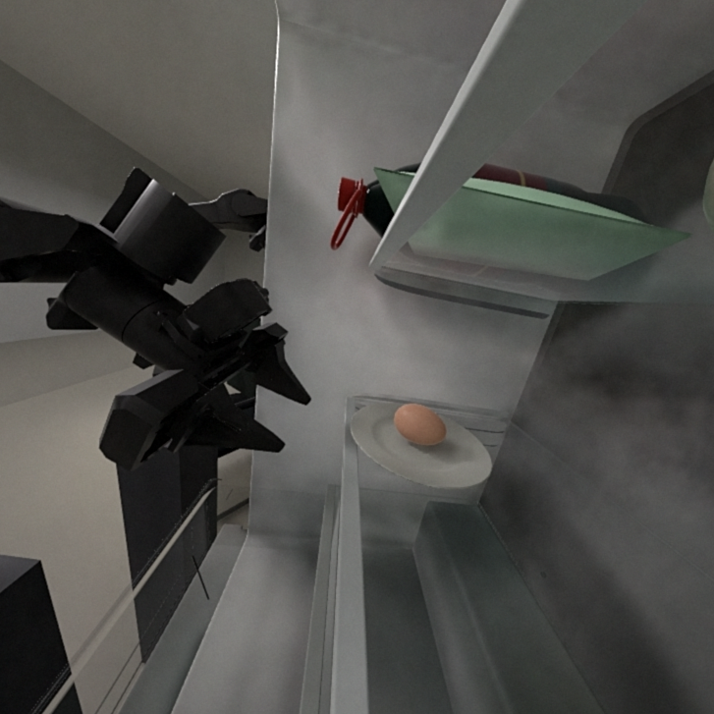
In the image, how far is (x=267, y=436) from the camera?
19.0 centimetres

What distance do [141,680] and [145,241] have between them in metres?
0.530

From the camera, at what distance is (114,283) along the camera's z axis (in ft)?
0.622

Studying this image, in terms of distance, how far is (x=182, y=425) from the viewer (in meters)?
0.158

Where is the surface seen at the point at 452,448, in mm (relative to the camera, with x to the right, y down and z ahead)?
(115, 110, 259)

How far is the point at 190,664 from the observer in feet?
1.001

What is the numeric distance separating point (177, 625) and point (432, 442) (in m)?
0.483

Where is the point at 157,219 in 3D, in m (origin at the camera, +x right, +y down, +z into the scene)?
(-0.147, -0.101, 0.182)

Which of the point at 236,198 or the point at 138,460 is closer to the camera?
the point at 138,460

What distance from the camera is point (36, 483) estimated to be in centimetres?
119.9

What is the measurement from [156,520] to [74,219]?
68.7 cm

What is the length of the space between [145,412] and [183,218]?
0.149 meters

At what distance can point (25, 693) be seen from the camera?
11.42 inches

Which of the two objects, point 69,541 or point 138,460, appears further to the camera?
point 69,541

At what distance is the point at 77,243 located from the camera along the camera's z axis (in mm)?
172

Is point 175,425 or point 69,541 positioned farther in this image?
point 69,541

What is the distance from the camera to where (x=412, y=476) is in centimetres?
19.0
